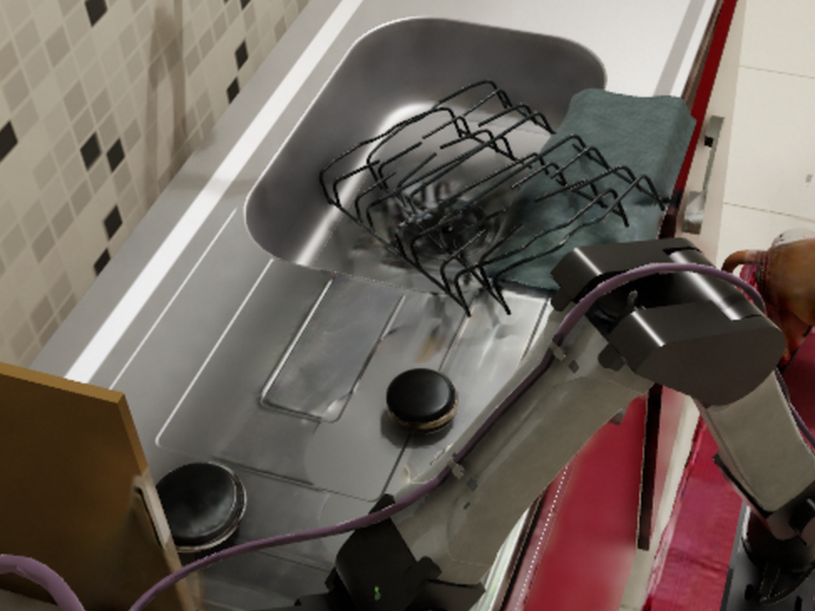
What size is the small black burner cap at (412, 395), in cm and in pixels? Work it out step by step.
Real span ≈ 6.3 cm
Edges: (386, 395), (453, 395)
Apparent span = 453 - 386 = 67 px
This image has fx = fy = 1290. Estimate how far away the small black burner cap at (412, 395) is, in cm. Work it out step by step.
Depth = focal length * real span / apparent span = 1290 * 6.3 / 67 = 121.3 cm
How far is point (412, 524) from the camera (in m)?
0.78
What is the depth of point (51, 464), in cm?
93.9
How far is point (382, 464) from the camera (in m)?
1.19
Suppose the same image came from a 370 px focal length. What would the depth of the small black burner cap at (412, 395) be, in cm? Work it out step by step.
Depth = focal length * real span / apparent span = 370 * 6.3 / 67 = 34.8 cm
